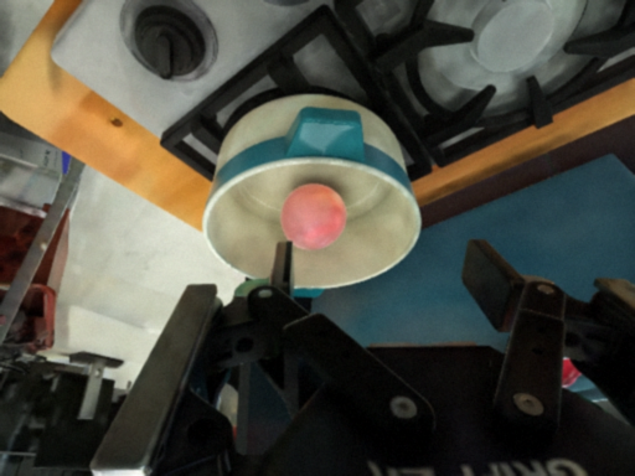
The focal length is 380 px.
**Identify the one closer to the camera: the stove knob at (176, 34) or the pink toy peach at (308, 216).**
The stove knob.

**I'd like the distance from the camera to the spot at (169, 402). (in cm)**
About 7.6 cm.

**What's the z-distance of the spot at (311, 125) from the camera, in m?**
About 0.157 m.

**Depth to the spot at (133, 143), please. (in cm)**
About 28.0 cm.

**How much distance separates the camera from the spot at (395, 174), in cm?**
About 18.5 cm.

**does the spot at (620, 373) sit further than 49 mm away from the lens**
Yes.

